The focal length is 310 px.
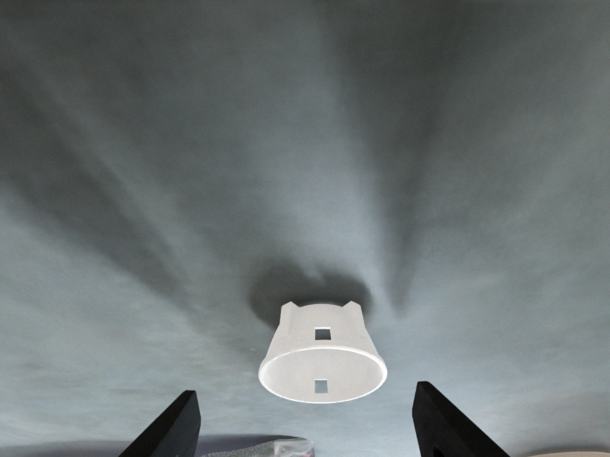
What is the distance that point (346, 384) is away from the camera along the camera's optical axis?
0.347ft

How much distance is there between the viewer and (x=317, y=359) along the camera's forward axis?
0.11 meters

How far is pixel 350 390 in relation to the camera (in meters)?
0.10

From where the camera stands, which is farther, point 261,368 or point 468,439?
point 261,368

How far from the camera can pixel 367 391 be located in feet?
0.33

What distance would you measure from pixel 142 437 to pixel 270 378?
0.128 ft

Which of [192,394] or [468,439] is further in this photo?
[192,394]

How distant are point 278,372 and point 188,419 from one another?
0.03m

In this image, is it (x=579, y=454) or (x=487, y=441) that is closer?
(x=487, y=441)

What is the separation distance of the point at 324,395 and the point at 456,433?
0.163 ft

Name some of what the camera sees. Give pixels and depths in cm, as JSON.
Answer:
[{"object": "white plastic ring", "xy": [350, 353], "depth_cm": 10.9}]

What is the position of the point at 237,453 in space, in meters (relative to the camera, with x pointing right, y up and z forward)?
(-0.040, -0.132, 0.180)

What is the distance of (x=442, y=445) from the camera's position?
0.07 metres

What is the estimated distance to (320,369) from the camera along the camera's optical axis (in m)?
0.11

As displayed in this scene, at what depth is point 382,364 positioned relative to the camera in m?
0.09

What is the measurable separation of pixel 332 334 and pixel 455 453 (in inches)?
1.44

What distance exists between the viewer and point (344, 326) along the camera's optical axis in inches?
3.49

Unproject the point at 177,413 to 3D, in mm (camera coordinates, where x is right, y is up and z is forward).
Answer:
(-32, -46, 76)
